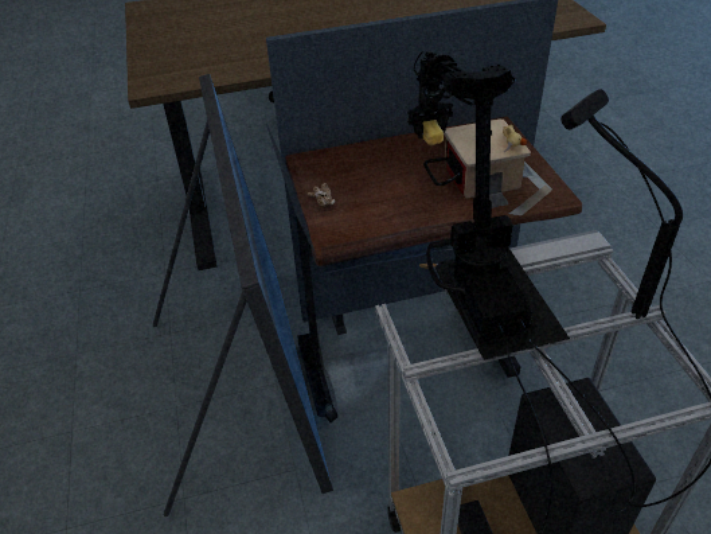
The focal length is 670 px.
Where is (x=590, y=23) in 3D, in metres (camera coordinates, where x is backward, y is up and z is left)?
(-2.143, 0.780, -0.755)

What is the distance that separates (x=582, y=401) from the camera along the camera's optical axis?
1407 mm

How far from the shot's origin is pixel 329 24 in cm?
220.9

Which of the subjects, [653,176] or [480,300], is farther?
[480,300]

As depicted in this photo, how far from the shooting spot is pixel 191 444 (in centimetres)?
158.0

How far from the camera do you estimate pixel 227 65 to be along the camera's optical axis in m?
2.021

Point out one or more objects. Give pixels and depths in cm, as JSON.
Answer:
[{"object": "drawer", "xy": [453, 164], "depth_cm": 153.2}]

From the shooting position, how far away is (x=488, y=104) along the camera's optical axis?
1.077 metres

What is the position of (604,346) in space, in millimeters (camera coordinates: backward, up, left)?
(-1456, -170, -535)

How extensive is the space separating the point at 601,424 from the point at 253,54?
1.450 metres

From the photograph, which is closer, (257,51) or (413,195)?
(413,195)

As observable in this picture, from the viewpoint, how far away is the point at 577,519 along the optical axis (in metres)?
1.302

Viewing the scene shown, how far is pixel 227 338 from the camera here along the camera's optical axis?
1380mm

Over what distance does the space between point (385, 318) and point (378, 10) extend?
139.3 centimetres

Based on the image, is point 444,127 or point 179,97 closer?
point 444,127

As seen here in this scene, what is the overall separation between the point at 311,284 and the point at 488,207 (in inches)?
34.15

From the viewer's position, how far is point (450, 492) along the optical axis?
3.367ft

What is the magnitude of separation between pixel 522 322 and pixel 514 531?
625 millimetres
